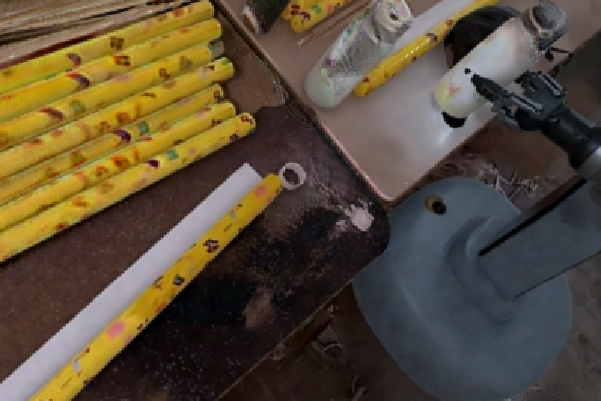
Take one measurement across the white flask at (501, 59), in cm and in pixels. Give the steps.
Physical size: about 7.0 cm
Edge pixels: (485, 39), (517, 78)
Apparent size = sqrt((517 - 485)^2 + (78 - 39)^2) = 50 px
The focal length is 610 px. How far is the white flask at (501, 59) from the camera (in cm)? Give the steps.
Distance = focal length * physical size / apparent size = 610 * 7.0 / 50 = 85.4 cm
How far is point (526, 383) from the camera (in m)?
1.52
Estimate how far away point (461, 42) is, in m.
1.07
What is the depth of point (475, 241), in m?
1.52
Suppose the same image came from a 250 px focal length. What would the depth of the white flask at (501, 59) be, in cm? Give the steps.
Distance = focal length * physical size / apparent size = 250 * 7.0 / 50 = 35.0 cm
